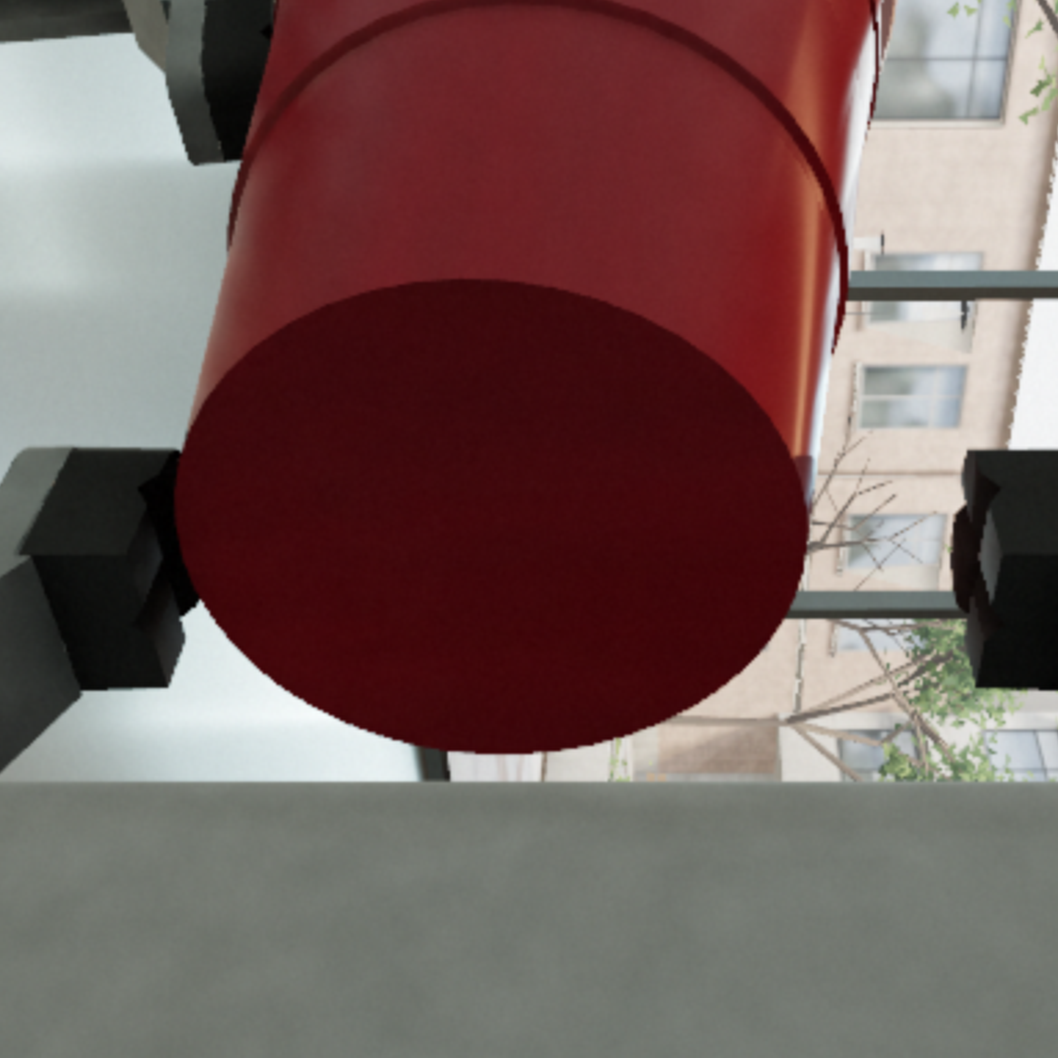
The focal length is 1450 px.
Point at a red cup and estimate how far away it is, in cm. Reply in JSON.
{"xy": [390, 465], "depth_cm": 12.5}
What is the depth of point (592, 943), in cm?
8.6
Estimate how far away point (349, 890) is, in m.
0.089
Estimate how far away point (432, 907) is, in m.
0.088
